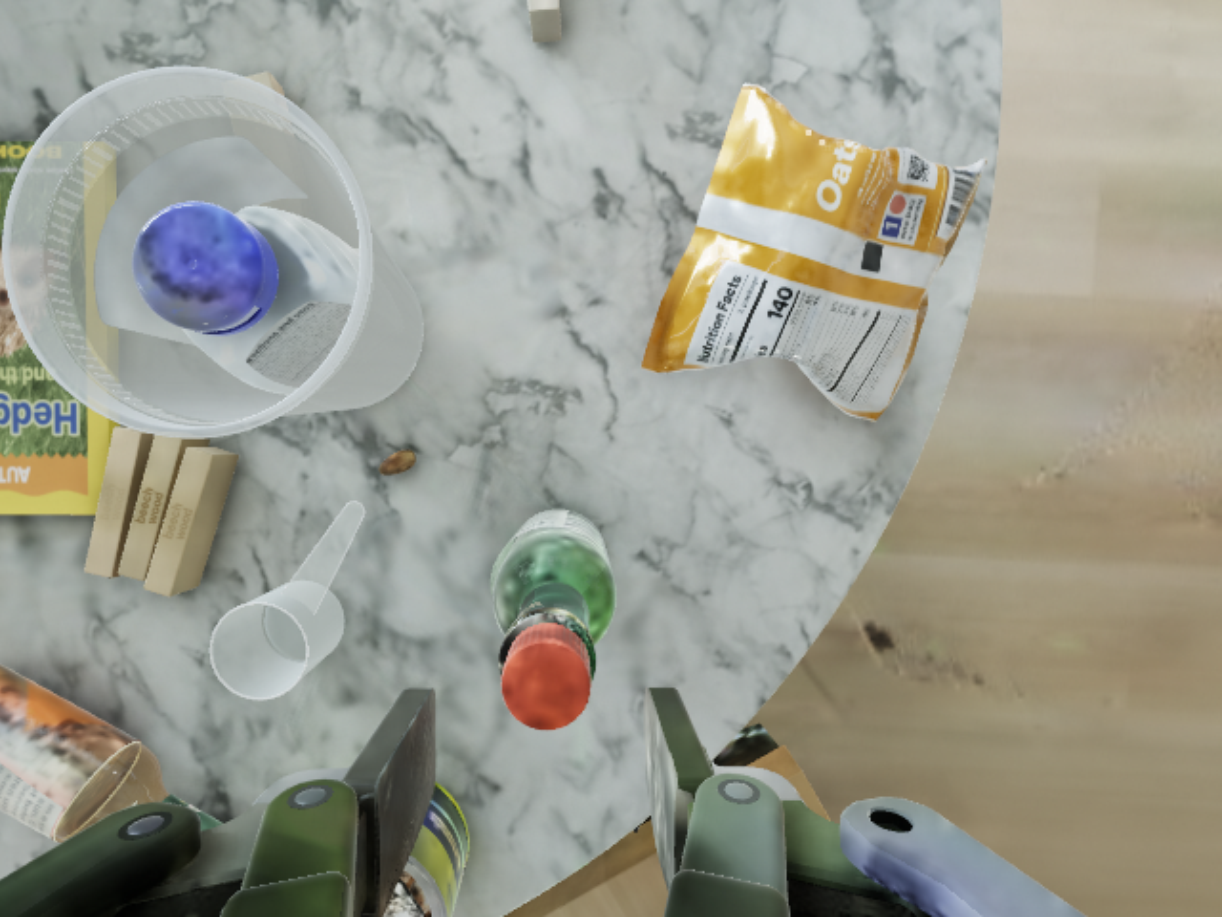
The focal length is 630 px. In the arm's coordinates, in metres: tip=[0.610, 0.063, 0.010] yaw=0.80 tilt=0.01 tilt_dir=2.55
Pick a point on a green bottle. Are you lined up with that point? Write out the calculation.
Green bottle: pixel (550, 577)
Going straight down, the gripper lands at: (547, 682)
Error right in the image ≈ -0.002 m
Error up in the image ≈ 0.012 m
Image right, in the arm's axes = (cos(yaw), sin(yaw)) = (cos(0.80), sin(0.80)) = (0.697, 0.717)
Image up, in the arm's axes = (-sin(yaw), cos(yaw)) = (-0.717, 0.697)
Move = error right × image right + error up × image up = -0.002 × (0.697, 0.717) + 0.012 × (-0.717, 0.697) = (-0.010, 0.007) m
New position = tip + move = (0.610, 0.063) + (-0.010, 0.007) = (0.600, 0.070) m
Distance to move = √((-0.010)² + 0.007²) = 0.012 m
Lined up (within 0.02 m)? 0.012 < 0.02, so yes
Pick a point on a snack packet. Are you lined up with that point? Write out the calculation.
Snack packet: pixel (863, 235)
Going straight down, the gripper lands at: (547, 682)
Error right in the image ≈ 0.125 m
Error up in the image ≈ 0.144 m
Image right, in the arm's axes = (cos(yaw), sin(yaw)) = (cos(0.80), sin(0.80)) = (0.697, 0.717)
Image up, in the arm's axes = (-sin(yaw), cos(yaw)) = (-0.717, 0.697)
Move = error right × image right + error up × image up = 0.125 × (0.697, 0.717) + 0.144 × (-0.717, 0.697) = (-0.016, 0.190) m
New position = tip + move = (0.610, 0.063) + (-0.016, 0.190) = (0.594, 0.253) m
Distance to move = √((-0.016)² + 0.190²) = 0.191 m
Lined up (within 0.02 m)? 0.191 ≥ 0.02, so no
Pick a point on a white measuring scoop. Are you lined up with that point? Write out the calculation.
White measuring scoop: pixel (249, 644)
Going straight down, the gripper lands at: (547, 682)
Error right in the image ≈ -0.160 m
Error up in the image ≈ -0.044 m (measured in the arm's xy plane; from this camera angle, the point appears above the landing spot)
Image right, in the arm's axes = (cos(yaw), sin(yaw)) = (cos(0.80), sin(0.80)) = (0.697, 0.717)
Image up, in the arm's axes = (-sin(yaw), cos(yaw)) = (-0.717, 0.697)
Move = error right × image right + error up × image up = -0.160 × (0.697, 0.717) + (-0.044) × (-0.717, 0.697) = (-0.080, -0.145) m
New position = tip + move = (0.610, 0.063) + (-0.080, -0.145) = (0.530, -0.082) m
Distance to move = √((-0.080)² + (-0.145)²) = 0.166 m
Lined up (within 0.02 m)? 0.166 ≥ 0.02, so no
